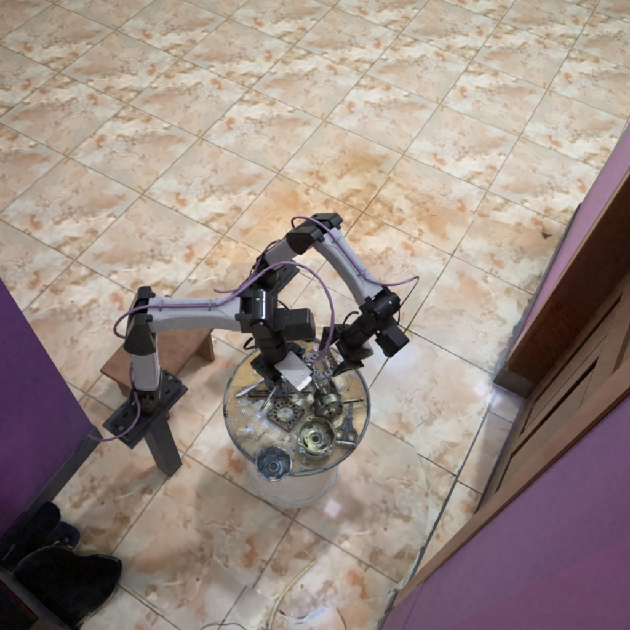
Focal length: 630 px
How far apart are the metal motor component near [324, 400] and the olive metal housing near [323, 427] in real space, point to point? Roughly 0.07 m.
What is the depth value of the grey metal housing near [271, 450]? Roughly 1.58 m.
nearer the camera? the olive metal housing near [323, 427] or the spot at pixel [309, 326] The closer one is the spot at pixel [309, 326].
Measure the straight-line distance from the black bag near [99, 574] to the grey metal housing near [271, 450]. I'd say 0.67 m.
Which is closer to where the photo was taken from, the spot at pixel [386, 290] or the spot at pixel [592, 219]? It looks like the spot at pixel [386, 290] is nearer.
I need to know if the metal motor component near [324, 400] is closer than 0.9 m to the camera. No
